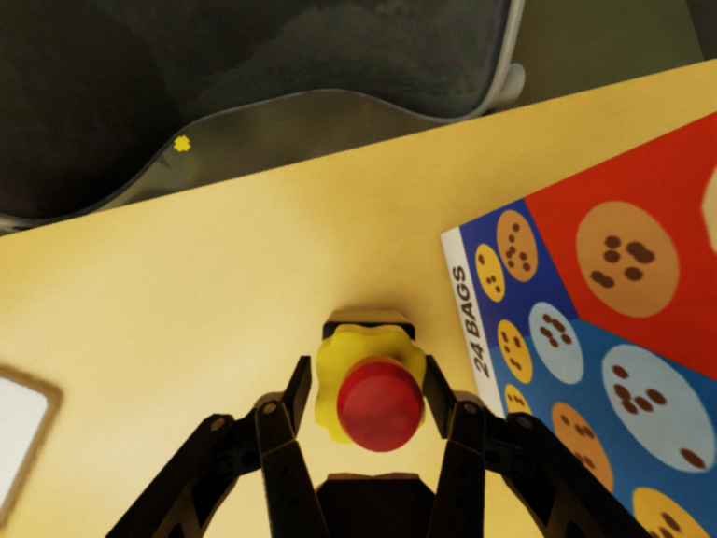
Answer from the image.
(1) Does the hand have to go higher or lower in its camera image to point at the surface at [344, 153]?
Solution: It's up.
(2) Does the hand have to go higher or lower in its camera image to point at the surface at [295, 256]?
Solution: It's up.
(3) The surface at [344, 153]: left or right of the hand?
Solution: I'd say left.
(4) fingertips to the surface at [254, 353] under 5 centimetres? Write 1 for yes and 0 for no.
Solution: 0
(5) Sideways adjustment for the surface at [295, 256]? Round it.
Solution: For the surface at [295, 256]: 6 centimetres to the left.
